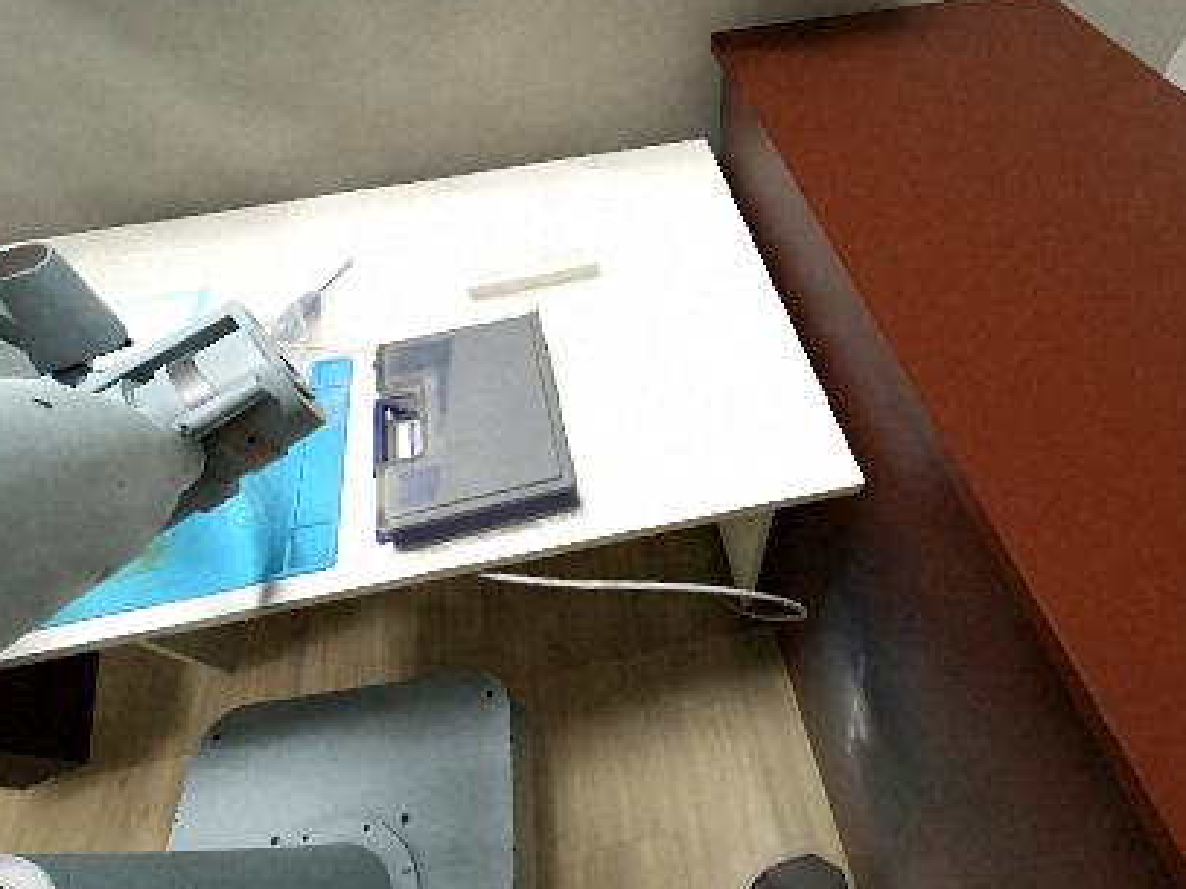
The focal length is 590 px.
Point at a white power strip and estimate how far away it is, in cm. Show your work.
Pixel: (584, 255)
Edge pixels: (466, 283), (597, 258)
Apparent span = sqrt((597 - 466)^2 + (283 - 258)^2) = 133 px
Real span: about 17.7 cm
Distance from the camera = focal length * real span / apparent span = 590 * 17.7 / 133 = 78.5 cm
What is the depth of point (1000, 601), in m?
0.476
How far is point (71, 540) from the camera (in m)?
0.149
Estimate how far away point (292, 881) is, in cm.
63.8
